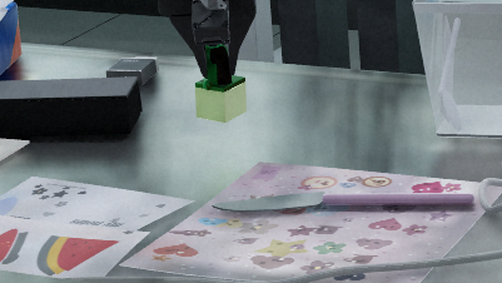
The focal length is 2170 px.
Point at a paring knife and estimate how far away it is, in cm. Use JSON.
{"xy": [266, 205], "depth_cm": 156.4}
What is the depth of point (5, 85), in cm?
180.2
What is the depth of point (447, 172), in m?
1.619
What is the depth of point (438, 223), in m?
1.517
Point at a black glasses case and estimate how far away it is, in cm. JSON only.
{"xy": [33, 102], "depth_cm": 176.4}
